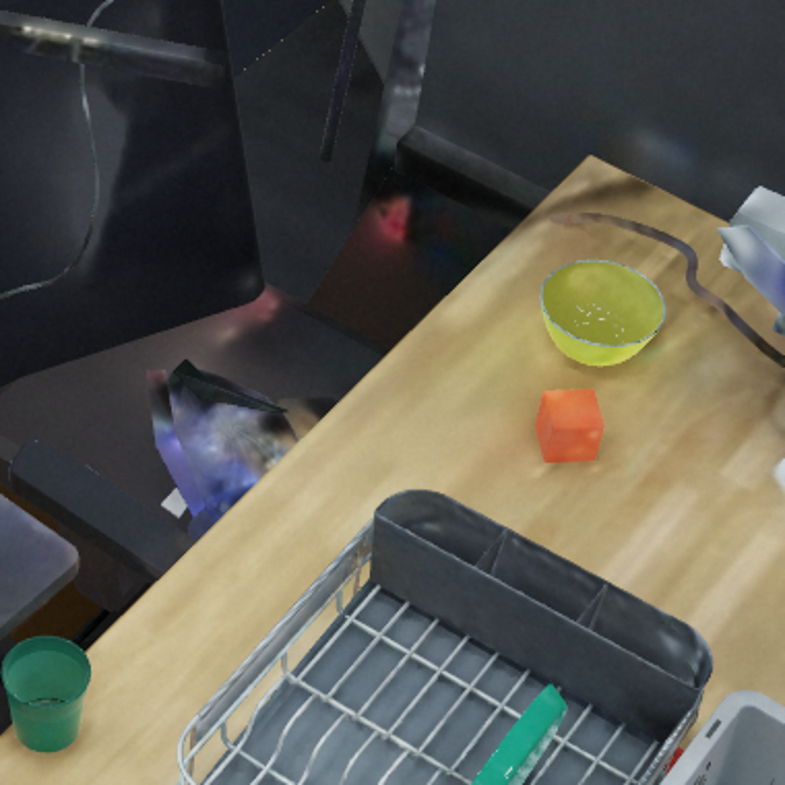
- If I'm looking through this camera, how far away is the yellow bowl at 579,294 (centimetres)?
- 218 cm
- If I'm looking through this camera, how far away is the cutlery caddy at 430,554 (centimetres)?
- 179 cm
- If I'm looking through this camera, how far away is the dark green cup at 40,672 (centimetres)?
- 183 cm
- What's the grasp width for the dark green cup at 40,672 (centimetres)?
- 6 cm
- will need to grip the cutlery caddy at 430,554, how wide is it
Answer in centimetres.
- 10 cm
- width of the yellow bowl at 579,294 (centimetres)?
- 12 cm
